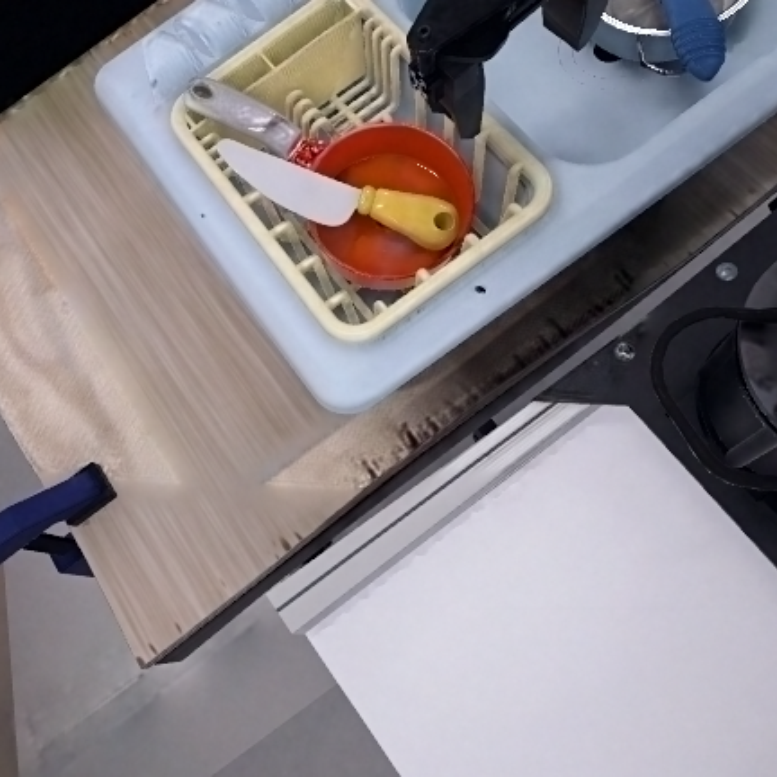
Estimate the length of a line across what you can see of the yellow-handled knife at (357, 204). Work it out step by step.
Physical size ≈ 12.3 cm
Endpoints: (233, 169), (458, 233)
Size in the image = √((458 − 233)² + (233 − 169)²) = 234 px
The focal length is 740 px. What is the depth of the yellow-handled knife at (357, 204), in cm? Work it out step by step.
Distance from the camera = focal length × physical size ÷ size in the image = 740 × 12.3 ÷ 234 = 38.9 cm
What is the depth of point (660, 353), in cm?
28.3
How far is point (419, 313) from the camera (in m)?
0.355
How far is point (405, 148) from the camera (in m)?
0.413
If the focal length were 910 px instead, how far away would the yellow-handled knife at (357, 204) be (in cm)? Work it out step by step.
Distance from the camera = focal length × physical size ÷ size in the image = 910 × 12.3 ÷ 234 = 47.8 cm
